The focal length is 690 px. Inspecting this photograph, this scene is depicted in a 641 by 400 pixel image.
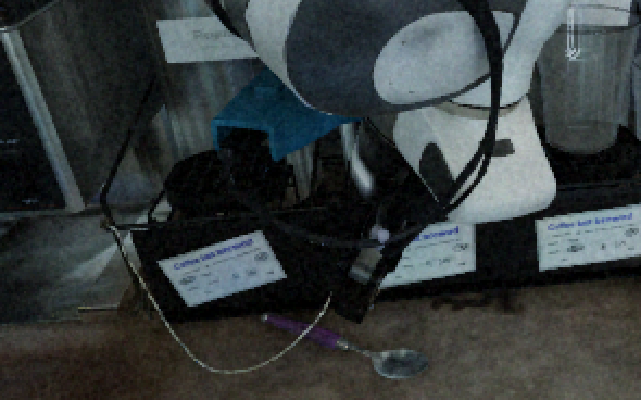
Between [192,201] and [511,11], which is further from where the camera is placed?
[192,201]

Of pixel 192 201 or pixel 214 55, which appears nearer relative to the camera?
pixel 192 201

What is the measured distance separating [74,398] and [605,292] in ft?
1.494

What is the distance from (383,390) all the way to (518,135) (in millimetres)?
264

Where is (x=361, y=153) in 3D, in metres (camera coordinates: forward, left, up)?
(0.413, -0.026, 0.028)

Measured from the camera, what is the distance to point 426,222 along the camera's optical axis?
0.314 meters

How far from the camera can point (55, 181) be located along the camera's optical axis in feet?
2.021

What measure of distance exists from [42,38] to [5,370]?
28.1 centimetres

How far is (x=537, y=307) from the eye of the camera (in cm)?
59.0

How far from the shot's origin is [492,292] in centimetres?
62.1

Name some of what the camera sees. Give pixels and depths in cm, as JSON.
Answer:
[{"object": "purple handled spoon", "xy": [392, 368], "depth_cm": 55.9}, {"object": "black rack", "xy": [453, 251], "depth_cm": 59.9}, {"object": "clear plastic container", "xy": [592, 101], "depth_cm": 56.5}]

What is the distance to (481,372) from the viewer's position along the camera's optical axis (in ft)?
1.753

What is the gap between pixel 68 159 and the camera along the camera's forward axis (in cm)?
61.7

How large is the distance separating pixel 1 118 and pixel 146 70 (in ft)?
0.713

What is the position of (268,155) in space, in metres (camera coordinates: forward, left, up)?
(0.702, 0.046, 0.043)

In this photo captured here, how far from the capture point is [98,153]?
66.8 centimetres

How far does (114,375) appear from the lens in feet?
2.030
